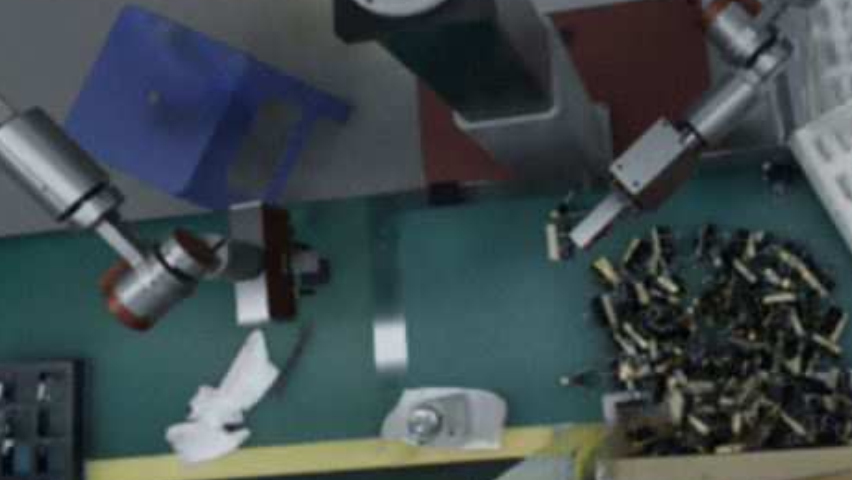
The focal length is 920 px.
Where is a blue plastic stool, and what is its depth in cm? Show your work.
Pixel: (202, 106)
Endpoints: (169, 194), (239, 50)
Size in pixels = √((239 - 169)² + (194 - 50)²) = 160 px
Real size ≈ 30.3 cm
Distance from the camera = focal length · real size / size in pixels = 920 · 30.3 / 160 = 174.2 cm
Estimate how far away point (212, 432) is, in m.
1.335
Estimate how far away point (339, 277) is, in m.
1.351
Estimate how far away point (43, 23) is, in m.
2.371
